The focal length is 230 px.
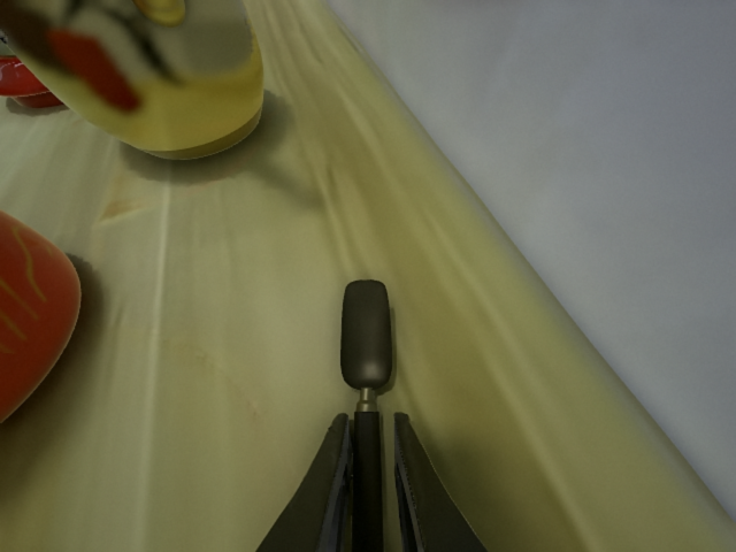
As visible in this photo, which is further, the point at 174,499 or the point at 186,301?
the point at 186,301

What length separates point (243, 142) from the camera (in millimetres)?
179

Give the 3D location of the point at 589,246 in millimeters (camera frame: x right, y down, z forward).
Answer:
(89, -12, 93)

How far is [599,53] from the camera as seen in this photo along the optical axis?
0.242 feet

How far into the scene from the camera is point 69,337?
111 mm

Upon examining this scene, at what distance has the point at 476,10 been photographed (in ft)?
0.350

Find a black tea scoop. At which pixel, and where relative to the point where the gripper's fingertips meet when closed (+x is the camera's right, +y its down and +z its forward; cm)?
(362, 327), offset (-0.4, -3.4, 1.6)

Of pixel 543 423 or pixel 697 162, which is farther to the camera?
pixel 543 423

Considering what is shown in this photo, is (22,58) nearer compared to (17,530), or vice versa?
(17,530)

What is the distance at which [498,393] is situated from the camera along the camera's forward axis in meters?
0.096

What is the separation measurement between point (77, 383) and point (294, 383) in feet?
0.320

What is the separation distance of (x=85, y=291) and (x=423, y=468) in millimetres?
182

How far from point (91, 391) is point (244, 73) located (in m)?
0.190

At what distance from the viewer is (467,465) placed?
0.086 m

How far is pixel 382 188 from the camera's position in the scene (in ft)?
0.499

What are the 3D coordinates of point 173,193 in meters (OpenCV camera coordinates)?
(-0.131, -0.055, 0.156)

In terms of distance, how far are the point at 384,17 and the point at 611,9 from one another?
184mm

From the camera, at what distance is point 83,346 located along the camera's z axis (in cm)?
11.0
